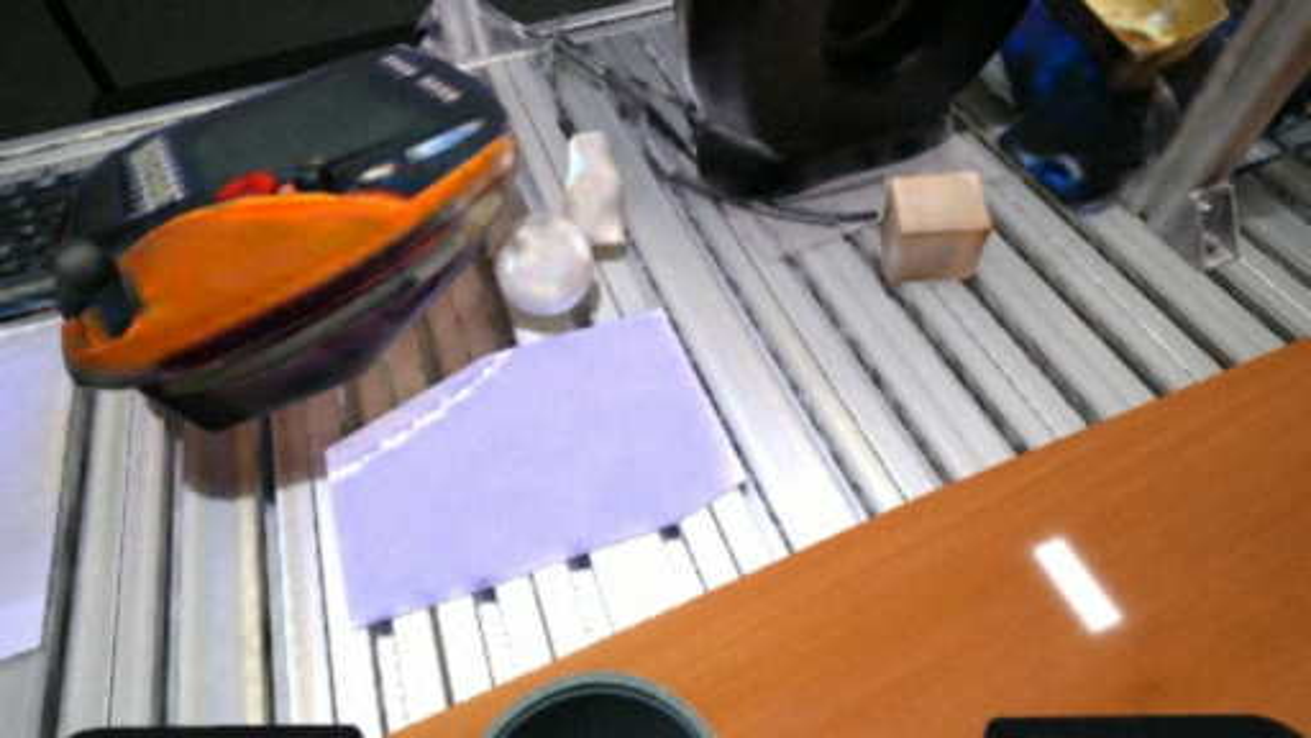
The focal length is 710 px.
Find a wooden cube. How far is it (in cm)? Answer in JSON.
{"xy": [928, 244], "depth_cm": 40.0}
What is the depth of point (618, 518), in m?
0.338
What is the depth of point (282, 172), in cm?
38.3
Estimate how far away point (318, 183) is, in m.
0.350
